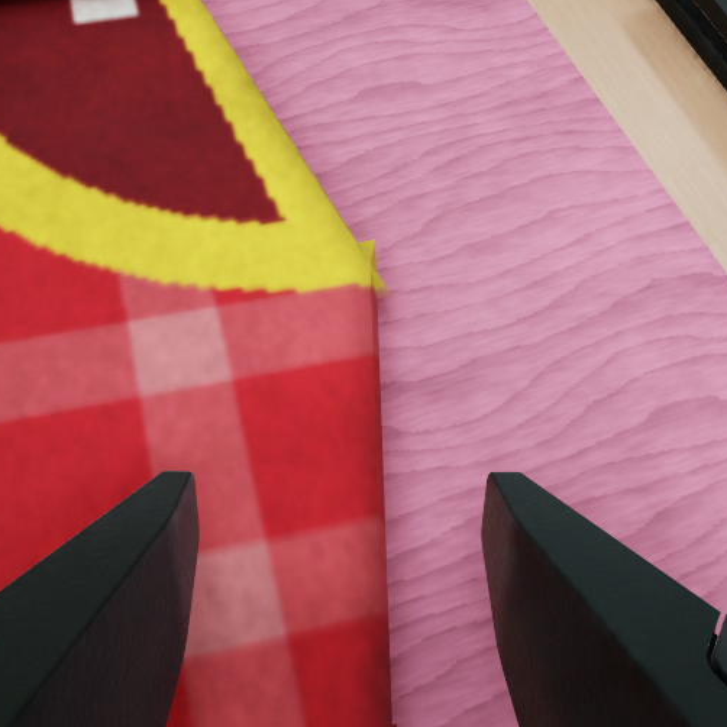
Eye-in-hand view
The depth of the surface at (464, 226) is 5.8 inches.
The depth of the surface at (343, 28) is 6.7 inches.
Relative to the camera, the surface at (580, 684) sits at a depth of 2.6 inches.
